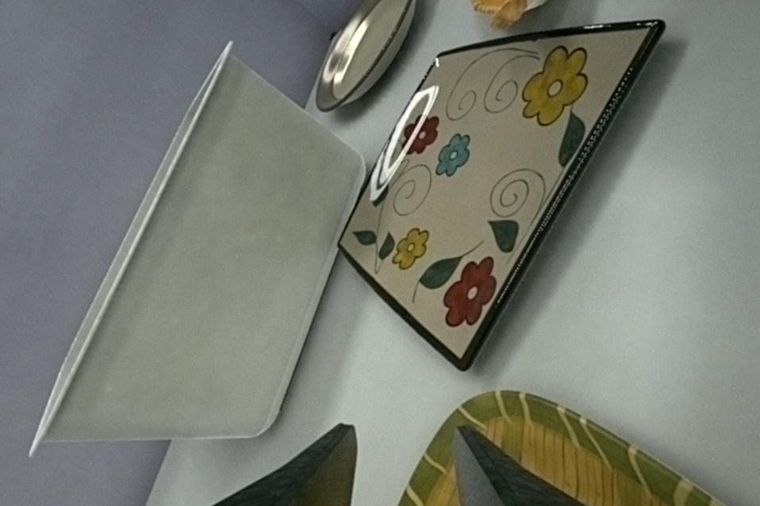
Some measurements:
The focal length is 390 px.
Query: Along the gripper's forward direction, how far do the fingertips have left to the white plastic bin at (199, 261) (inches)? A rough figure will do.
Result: around 7 inches
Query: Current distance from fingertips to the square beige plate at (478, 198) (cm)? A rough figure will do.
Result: around 18 centimeters
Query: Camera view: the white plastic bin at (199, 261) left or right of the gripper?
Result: left
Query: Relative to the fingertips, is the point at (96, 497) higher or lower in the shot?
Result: lower
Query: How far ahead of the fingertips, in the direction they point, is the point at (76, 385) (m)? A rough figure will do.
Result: around 0.11 meters
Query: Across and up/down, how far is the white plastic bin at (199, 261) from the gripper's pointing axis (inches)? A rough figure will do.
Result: 6 inches to the left and 3 inches down
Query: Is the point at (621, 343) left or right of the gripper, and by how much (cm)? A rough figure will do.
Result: 10 centimeters to the right
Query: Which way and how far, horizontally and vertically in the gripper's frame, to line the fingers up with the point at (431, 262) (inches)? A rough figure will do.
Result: 1 inch to the right and 2 inches down
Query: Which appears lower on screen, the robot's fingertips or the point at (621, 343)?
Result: the robot's fingertips
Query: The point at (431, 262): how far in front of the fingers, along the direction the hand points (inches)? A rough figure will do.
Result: around 6 inches
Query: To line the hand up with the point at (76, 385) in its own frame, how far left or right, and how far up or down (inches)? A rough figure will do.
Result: 9 inches to the left and 5 inches down
